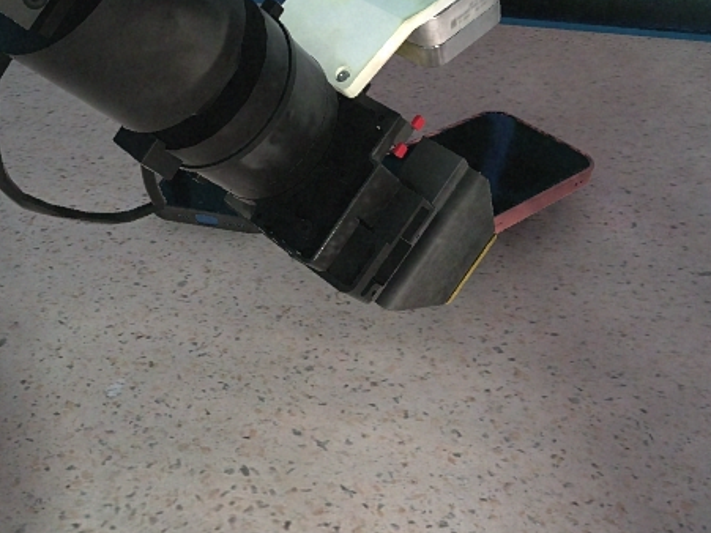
The black phone case at 178,213 or the surface at 475,434, which one's closer?
Answer:
The surface at 475,434.
depth of the red phone case at 522,213
(Unit: centimetres)
Answer:
39.4 cm.
I want to know how far the surface at 655,464 is from the camera. (Unit: centimetres)
Answer:
32.2 cm.
depth of the surface at 30,253 relative to the surface at 346,18, how much more
(Unit: centimetres)
Answer:
12.9 cm.
